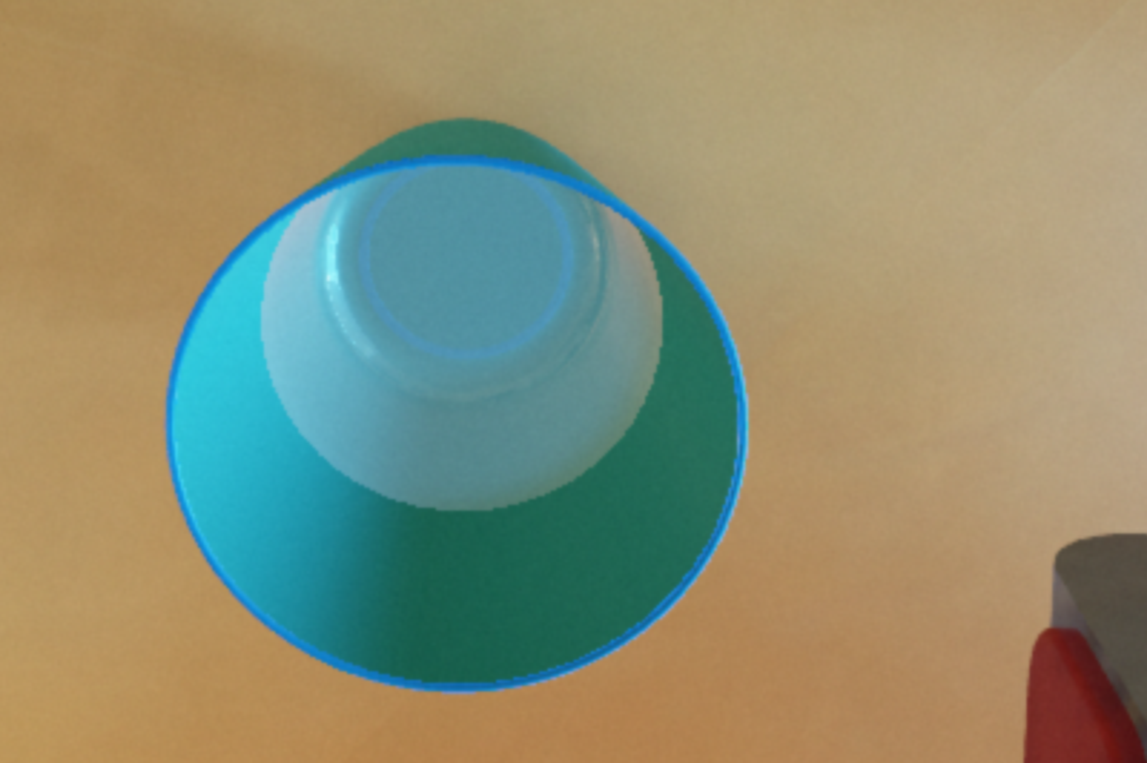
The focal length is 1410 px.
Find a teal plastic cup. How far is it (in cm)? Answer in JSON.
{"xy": [414, 351], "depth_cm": 23.3}
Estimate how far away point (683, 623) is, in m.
0.293
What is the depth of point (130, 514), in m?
0.286
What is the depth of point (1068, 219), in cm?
26.7
